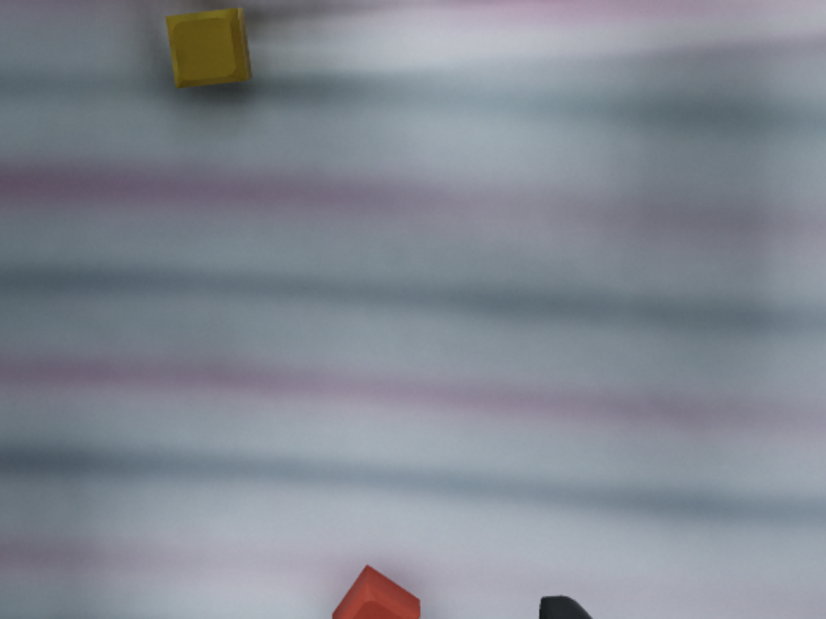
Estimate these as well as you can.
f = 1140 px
- Along the gripper's own up/down axis, how far is the spot at pixel x=220, y=36 from the gripper's pointing line? Measure in millimeters.
- 47 mm up
- Check whether the end effector's approach axis comes within 20 mm of the spot at pixel x=341, y=605. Answer yes or no.
- no
- Project the fingertip-to-spot at pixel x=382, y=614 vector onto the approach axis: how long is it? Measure in millimeters.
- 48 mm
- Given the gripper's current pointing direction, how far ahead of the fingertips is the spot at pixel x=220, y=36? Measure in millimeters.
- 65 mm
- How much more must the gripper move forward for its fingers to be level with the spot at pixel x=341, y=605? Measure in millimeters.
- 53 mm
- If I wanted my jaws lined up with the spot at pixel x=220, y=36, how far would I slide sideways? Measure in millimeters.
- 22 mm to the left
